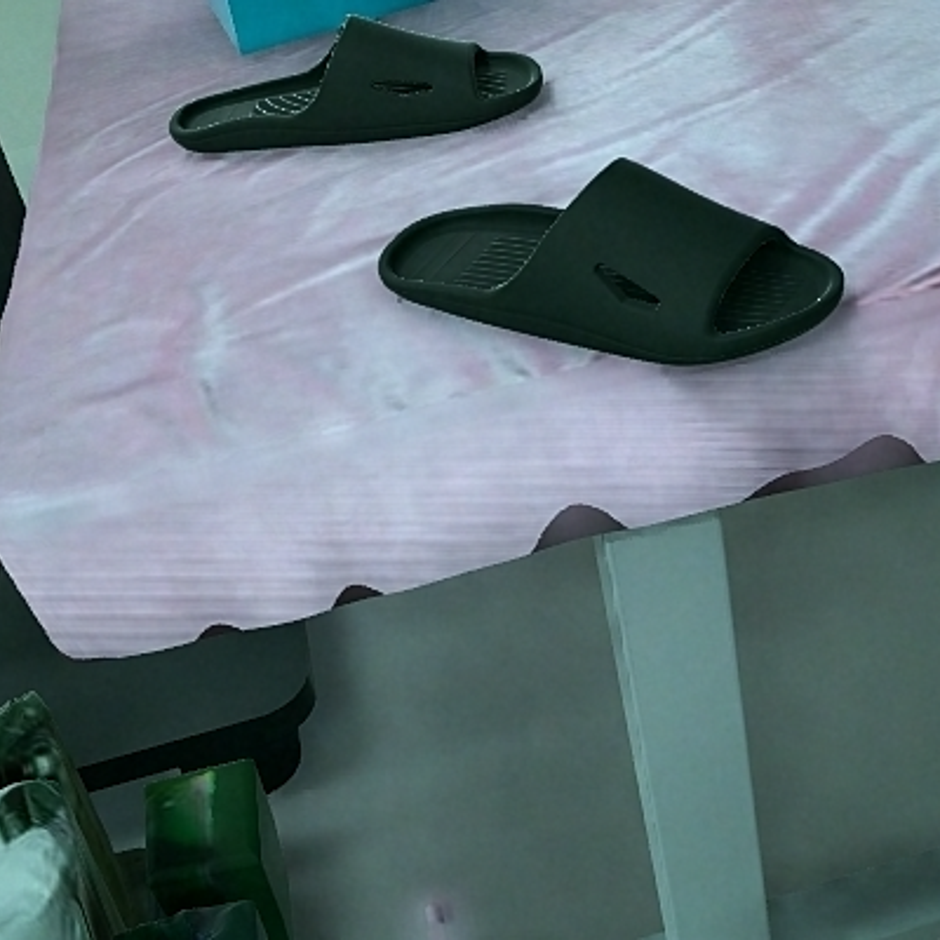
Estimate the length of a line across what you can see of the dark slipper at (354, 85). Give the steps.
Real size: about 8.9 cm
Opposite edges: (350, 14), (358, 142)
Size in pixels = sqrt((358 - 350)^2 + (142 - 14)^2) = 128 px
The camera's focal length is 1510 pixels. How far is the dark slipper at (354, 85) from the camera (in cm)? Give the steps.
Depth = focal length * real size / size in pixels = 1510 * 8.9 / 128 = 105.0 cm
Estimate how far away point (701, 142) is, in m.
0.990
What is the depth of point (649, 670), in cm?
104.2
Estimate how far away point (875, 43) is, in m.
1.073
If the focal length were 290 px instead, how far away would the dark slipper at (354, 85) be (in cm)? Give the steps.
Depth = focal length * real size / size in pixels = 290 * 8.9 / 128 = 20.2 cm
